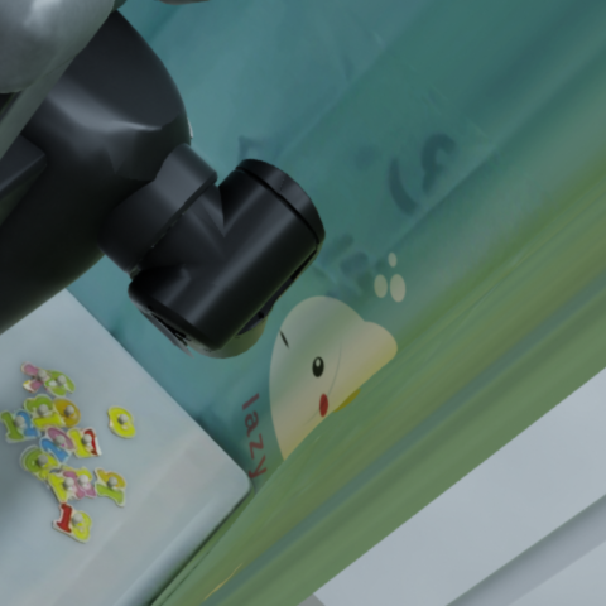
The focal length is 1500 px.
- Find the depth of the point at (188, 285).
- approximately 1097 mm
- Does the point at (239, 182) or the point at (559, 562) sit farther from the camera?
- the point at (239, 182)
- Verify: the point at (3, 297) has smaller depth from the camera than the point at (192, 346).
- yes
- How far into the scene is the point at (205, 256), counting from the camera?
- approximately 1100 mm
